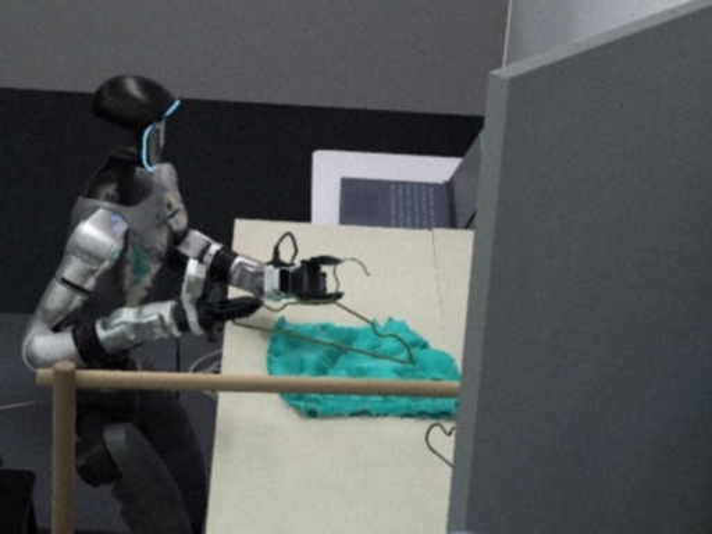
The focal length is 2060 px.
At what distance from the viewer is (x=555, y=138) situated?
6.965 feet

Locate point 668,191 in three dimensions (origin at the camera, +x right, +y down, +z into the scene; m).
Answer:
(0.354, -0.086, 2.340)

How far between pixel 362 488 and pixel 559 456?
36.62 inches

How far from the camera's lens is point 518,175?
6.867 feet

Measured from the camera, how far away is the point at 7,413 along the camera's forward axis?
4907mm

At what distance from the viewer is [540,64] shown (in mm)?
2065

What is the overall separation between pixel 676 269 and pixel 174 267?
1486 millimetres

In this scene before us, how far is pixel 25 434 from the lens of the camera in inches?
190.02

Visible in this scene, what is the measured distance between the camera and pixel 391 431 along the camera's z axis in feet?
11.201

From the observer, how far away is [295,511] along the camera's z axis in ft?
10.423

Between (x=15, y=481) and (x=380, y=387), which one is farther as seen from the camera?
(x=15, y=481)

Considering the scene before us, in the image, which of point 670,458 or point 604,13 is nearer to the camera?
point 670,458

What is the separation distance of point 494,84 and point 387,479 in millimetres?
1349

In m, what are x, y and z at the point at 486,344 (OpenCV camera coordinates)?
(0.136, 0.081, 2.154)

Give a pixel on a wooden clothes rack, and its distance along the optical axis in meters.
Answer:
(57, 376), 2.840 meters

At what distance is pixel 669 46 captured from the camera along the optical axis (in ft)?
7.334

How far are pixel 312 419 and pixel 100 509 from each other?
4.141ft

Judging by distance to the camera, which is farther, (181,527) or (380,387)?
(181,527)
